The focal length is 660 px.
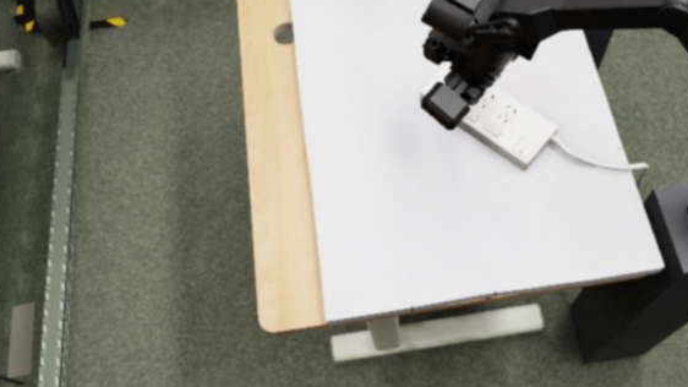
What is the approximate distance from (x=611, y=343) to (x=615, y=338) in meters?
0.046

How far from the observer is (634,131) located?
5.826ft

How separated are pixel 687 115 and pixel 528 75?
3.030 feet

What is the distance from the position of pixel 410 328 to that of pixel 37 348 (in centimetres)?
94.0

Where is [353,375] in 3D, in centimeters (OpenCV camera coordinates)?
(2.3, 43.7, 157.3)

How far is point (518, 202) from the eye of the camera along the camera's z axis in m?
1.010

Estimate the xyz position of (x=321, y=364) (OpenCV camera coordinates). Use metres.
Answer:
(-0.054, 0.414, 1.594)

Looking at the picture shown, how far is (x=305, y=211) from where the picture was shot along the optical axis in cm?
106.5

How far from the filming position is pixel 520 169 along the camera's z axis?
3.394 ft

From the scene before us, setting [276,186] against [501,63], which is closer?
[501,63]

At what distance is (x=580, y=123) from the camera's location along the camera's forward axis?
1.059 metres

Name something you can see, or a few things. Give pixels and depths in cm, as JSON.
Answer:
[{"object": "white power strip", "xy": [501, 120], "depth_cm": 104.8}, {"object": "white power cord", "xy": [562, 146], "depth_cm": 102.5}]

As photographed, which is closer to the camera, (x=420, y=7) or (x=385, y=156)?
(x=385, y=156)

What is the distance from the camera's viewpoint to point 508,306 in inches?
63.09

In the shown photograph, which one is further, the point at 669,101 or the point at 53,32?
the point at 53,32

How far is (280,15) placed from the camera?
4.100ft

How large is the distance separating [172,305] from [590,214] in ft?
3.658

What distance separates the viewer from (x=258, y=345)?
1.632 m
